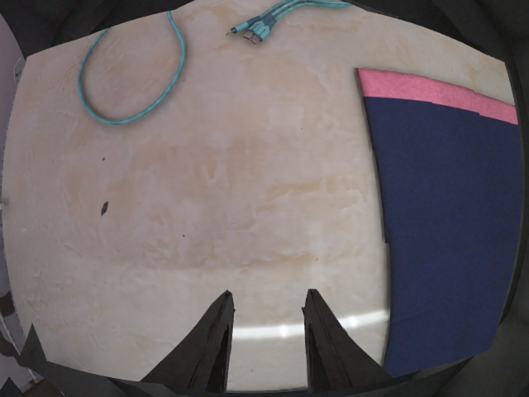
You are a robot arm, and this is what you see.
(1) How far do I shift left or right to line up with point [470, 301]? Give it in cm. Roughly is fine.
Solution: 20 cm right
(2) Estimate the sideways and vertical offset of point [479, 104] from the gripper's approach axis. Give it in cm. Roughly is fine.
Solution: 22 cm right, then 10 cm up
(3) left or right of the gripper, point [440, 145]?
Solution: right
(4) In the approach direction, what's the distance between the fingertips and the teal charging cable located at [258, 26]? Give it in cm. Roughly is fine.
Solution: 15 cm
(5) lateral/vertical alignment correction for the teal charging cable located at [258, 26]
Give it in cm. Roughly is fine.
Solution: 1 cm left, then 14 cm up
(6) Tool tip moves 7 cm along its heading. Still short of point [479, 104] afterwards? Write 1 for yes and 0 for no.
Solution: 1
